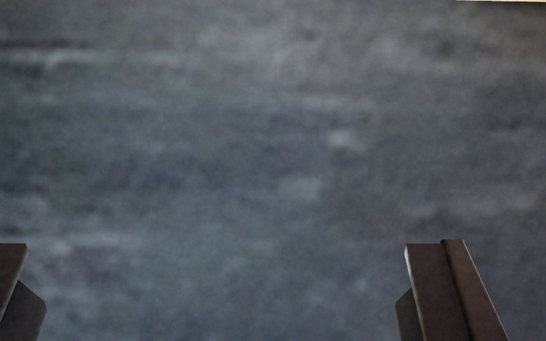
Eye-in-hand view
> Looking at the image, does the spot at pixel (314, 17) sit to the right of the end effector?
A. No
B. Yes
B
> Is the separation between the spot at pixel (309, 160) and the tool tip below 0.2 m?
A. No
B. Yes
B
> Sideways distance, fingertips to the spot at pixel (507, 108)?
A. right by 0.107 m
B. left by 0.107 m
A
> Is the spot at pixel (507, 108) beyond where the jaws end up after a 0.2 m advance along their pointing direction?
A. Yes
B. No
B
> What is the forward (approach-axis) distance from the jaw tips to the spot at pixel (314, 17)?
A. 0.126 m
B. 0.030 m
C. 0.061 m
A
